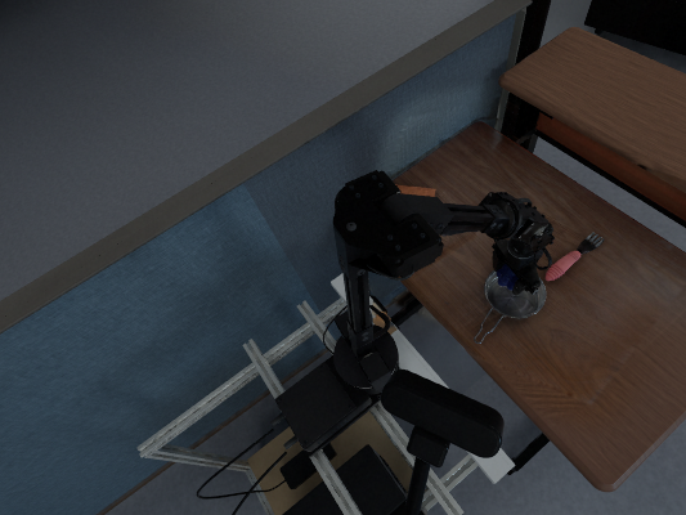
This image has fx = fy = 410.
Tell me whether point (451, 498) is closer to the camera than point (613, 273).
Yes.
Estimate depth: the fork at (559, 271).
0.710 m.
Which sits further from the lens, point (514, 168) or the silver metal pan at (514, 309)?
Point (514, 168).
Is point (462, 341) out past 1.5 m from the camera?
No.
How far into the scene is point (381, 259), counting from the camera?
0.366 m.
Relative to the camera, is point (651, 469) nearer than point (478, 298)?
No.
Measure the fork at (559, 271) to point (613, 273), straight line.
0.093 m.
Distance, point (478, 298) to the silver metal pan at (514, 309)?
0.062 m.
